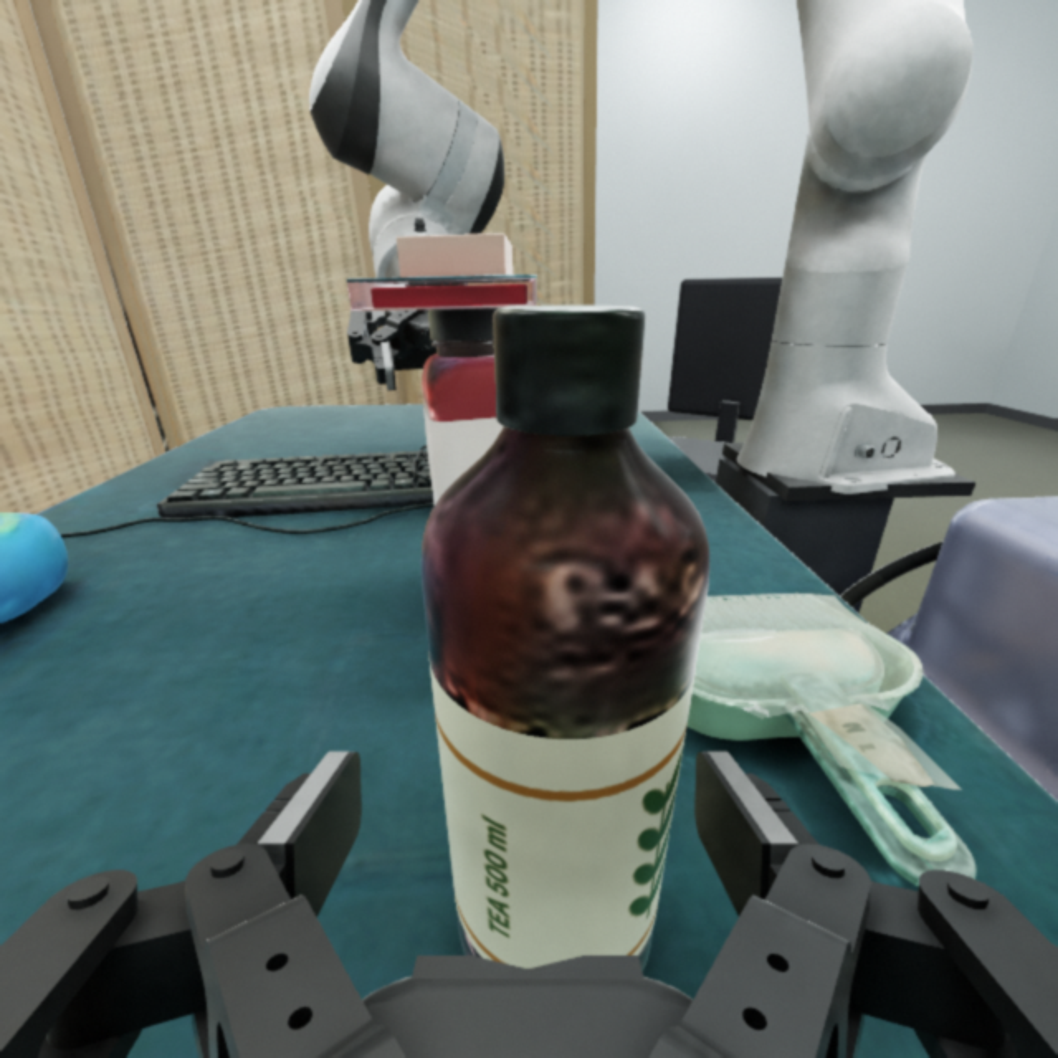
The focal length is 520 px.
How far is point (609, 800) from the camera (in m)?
0.11
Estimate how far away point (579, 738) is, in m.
0.10
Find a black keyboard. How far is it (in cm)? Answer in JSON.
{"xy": [369, 483], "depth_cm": 55.4}
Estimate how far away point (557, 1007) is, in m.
0.07
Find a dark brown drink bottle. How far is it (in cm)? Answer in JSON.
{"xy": [579, 572], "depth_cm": 8.8}
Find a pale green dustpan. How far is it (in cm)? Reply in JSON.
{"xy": [781, 660], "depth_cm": 25.6}
